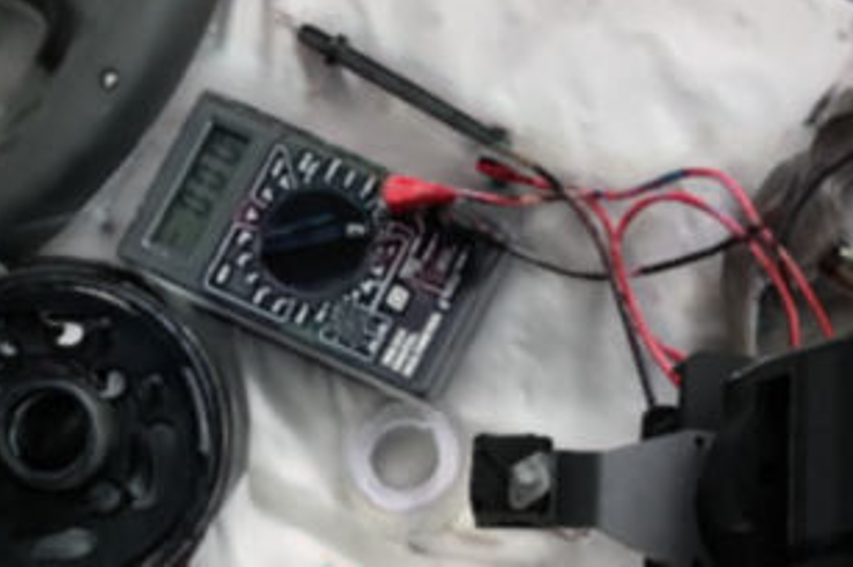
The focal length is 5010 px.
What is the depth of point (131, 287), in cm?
177.0
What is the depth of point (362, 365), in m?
1.76
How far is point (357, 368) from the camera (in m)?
1.76
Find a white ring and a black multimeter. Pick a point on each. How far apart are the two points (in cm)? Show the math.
White ring: pixel (429, 487), depth ≈ 175.2 cm
Black multimeter: pixel (276, 198), depth ≈ 178.1 cm
Gap in the image plane ≈ 11.4 cm
Depth gap = 178.1 - 175.2 = 2.9 cm
Distance = √(gap in the image plane² + depth gap²) = √(11.4² + 2.9²) = 11.8 cm
